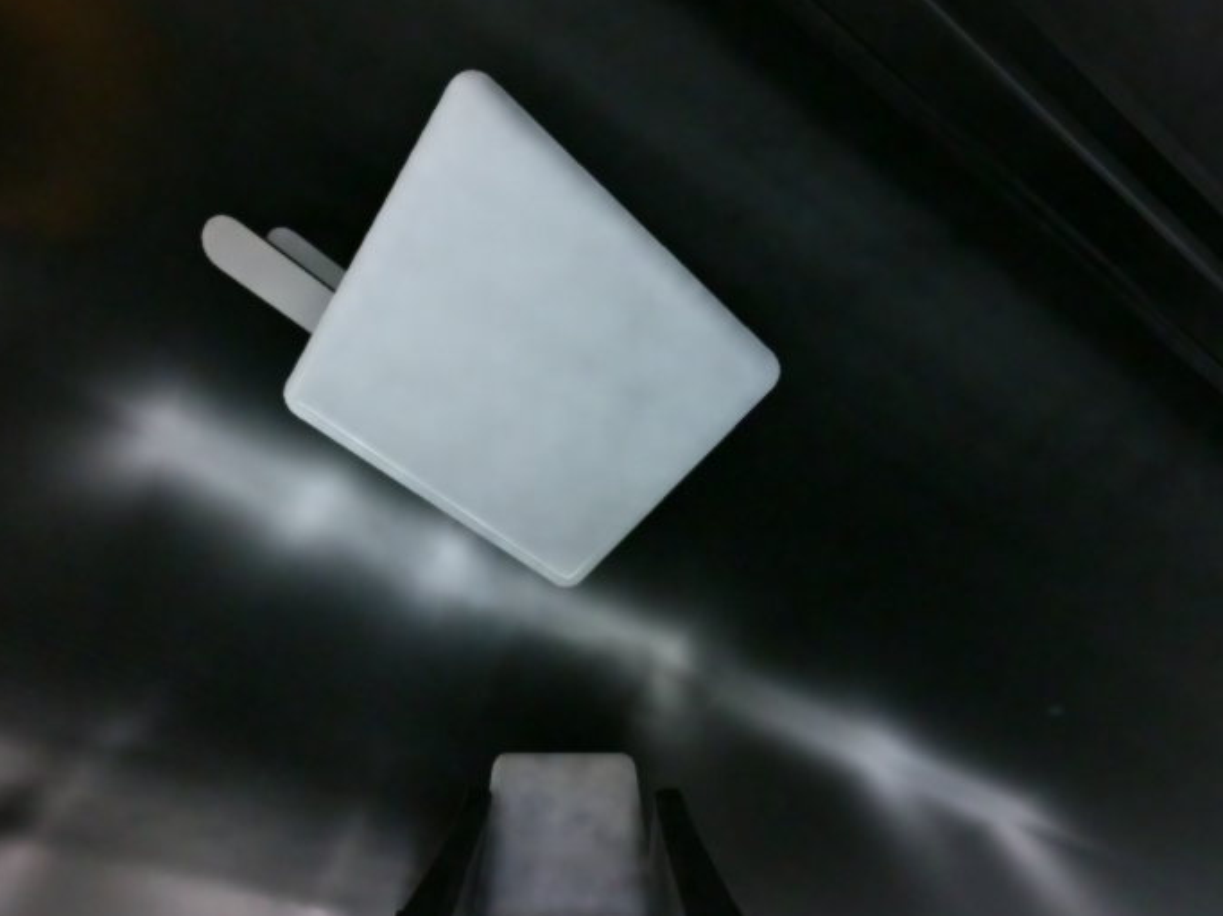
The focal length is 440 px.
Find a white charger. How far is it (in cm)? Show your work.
Location: (581, 330)
Edge pixels: (347, 448), (604, 190)
Size in the image = √((604 − 347)² + (448 − 190)²) = 364 px
True size ≈ 4.5 cm
Depth = focal length × true size ÷ size in the image = 440 × 4.5 ÷ 364 = 5.4 cm
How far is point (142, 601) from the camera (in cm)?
10.1
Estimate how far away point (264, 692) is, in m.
0.11
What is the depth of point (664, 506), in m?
0.09
